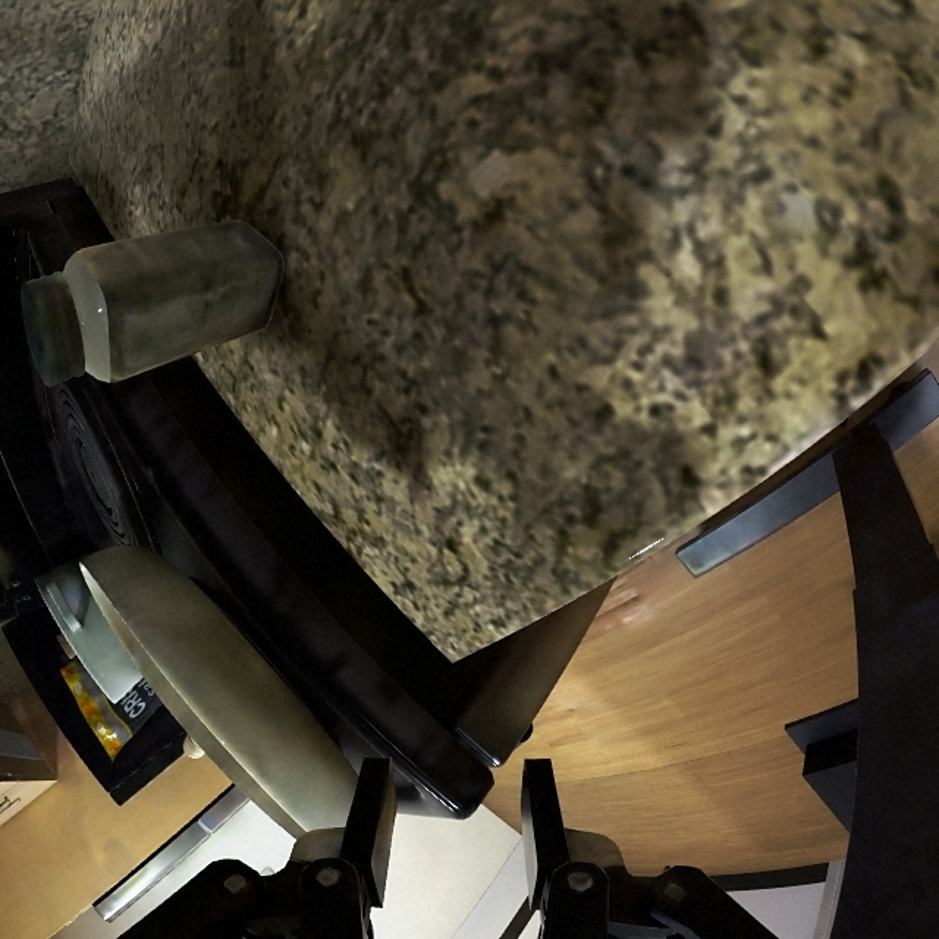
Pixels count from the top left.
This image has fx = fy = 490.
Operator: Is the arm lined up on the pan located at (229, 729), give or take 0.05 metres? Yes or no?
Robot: no
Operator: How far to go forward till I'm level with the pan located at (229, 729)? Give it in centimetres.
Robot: roughly 5.7 centimetres
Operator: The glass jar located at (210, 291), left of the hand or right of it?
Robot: left
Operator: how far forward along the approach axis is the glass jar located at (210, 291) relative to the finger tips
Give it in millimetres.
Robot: roughly 78 millimetres
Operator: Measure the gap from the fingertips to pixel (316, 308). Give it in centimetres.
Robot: roughly 19.4 centimetres
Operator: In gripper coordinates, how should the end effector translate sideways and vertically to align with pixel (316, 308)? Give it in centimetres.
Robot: left: 6.6 centimetres; up: 14.6 centimetres
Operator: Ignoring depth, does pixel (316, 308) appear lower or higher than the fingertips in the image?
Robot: higher
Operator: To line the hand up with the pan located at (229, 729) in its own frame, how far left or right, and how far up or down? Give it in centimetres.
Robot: left: 10.3 centimetres; down: 3.7 centimetres
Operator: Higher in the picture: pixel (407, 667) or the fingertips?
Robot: pixel (407, 667)
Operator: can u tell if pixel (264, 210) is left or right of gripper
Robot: left
